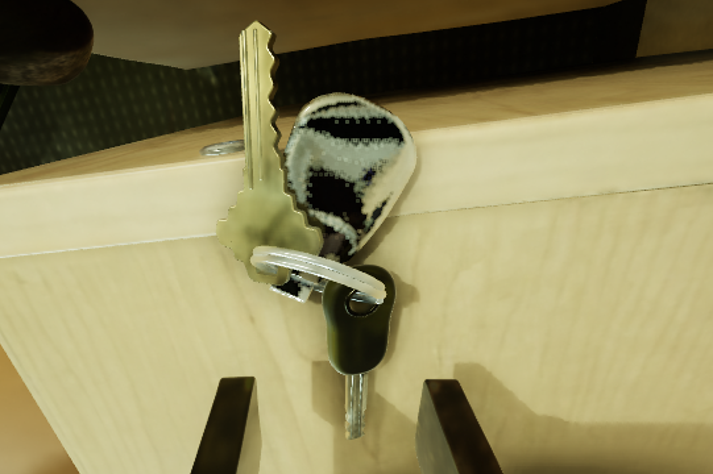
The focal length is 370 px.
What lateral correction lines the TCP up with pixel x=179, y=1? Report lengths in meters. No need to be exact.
0.10 meters left to line up with pixel x=179, y=1.
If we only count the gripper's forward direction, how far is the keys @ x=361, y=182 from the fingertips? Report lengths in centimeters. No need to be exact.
About 2 centimeters, forward only.
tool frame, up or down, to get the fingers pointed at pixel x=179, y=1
It's up.
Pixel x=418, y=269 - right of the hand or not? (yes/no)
yes
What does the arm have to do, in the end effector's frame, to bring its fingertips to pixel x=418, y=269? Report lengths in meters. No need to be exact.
It's 0.02 meters right, 0.02 meters up and 0.02 meters forward.
